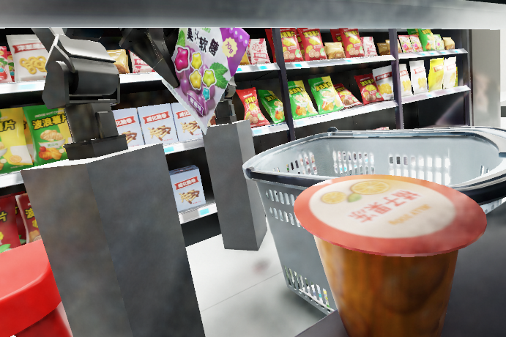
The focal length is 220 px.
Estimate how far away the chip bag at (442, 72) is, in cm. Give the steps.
Actual size ≈ 22.0 cm
Endpoints: (442, 57), (442, 89)
Size in the image = 89 - 57 = 32 px
Depth = focal length * actual size / size in the image = 220 * 22.0 / 32 = 151.2 cm
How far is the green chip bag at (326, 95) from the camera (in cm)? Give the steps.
Actual size ≈ 22.4 cm
Endpoints: (319, 76), (332, 112)
Size in the image = sqrt((332 - 319)^2 + (112 - 76)^2) = 38 px
Depth = focal length * actual size / size in the image = 220 * 22.4 / 38 = 129.7 cm
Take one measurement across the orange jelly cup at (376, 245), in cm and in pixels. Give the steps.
Actual size ≈ 9.9 cm
Endpoints: (344, 328), (405, 176)
Size in the image = sqrt((405 - 344)^2 + (328 - 176)^2) = 164 px
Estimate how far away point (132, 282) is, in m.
0.322
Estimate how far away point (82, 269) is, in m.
0.321
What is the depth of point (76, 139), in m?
0.336
